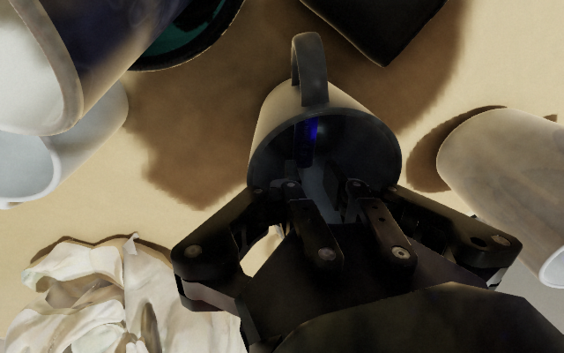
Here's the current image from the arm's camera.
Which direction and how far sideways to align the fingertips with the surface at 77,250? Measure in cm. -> 25.3 centimetres to the left
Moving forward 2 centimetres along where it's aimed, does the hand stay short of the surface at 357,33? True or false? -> False
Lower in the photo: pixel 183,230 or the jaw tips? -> Pixel 183,230
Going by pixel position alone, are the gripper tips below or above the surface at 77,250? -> Above
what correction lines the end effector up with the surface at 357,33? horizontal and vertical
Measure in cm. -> 2.8 centimetres to the right and 9.1 centimetres up
